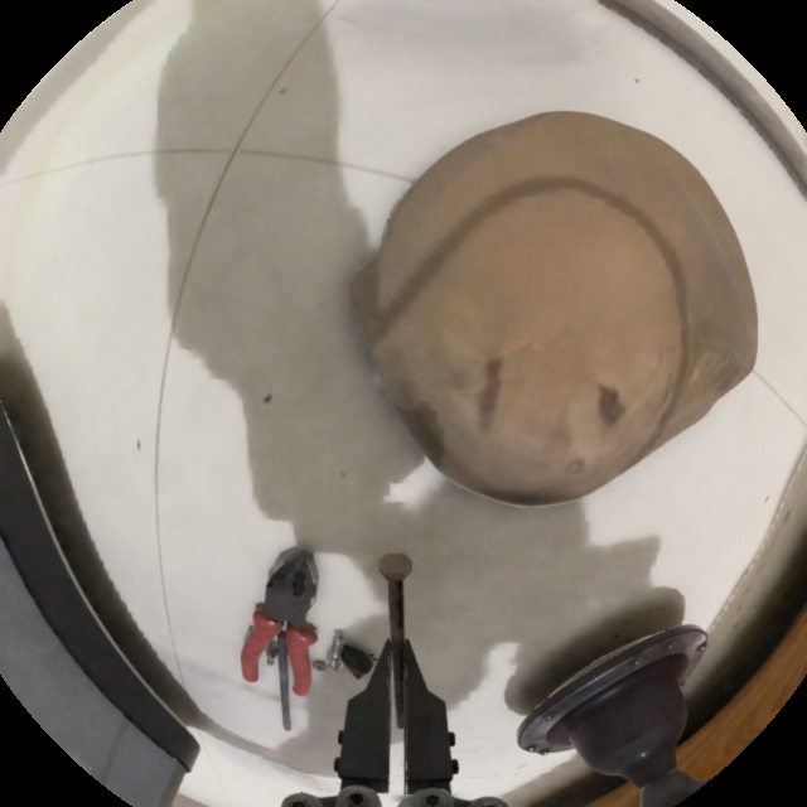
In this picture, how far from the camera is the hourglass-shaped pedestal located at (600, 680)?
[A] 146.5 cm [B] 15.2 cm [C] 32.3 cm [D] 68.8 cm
[B]

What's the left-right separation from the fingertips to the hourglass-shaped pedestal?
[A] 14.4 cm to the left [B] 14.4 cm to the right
[B]

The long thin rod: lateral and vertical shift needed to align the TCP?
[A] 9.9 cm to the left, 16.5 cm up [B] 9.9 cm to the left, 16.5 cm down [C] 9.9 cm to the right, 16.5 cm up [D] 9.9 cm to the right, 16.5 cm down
[B]

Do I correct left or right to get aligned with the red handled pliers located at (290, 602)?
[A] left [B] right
[A]

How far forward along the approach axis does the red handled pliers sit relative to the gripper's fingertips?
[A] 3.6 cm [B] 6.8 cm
[B]

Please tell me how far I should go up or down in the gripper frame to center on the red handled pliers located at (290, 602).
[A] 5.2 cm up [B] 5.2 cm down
[B]

